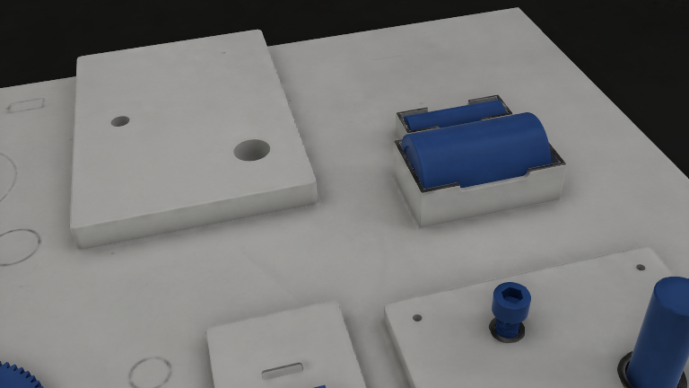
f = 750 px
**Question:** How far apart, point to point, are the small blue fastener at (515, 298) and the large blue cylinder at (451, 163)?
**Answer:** 73 millimetres

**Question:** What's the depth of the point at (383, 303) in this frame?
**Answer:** 289 millimetres

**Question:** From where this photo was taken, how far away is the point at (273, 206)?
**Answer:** 329 millimetres

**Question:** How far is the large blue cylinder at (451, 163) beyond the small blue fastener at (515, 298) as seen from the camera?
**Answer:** 51 millimetres

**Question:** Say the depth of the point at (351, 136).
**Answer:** 375 millimetres

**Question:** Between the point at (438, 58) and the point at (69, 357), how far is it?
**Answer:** 261 millimetres

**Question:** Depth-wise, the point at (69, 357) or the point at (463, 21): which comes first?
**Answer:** the point at (69, 357)

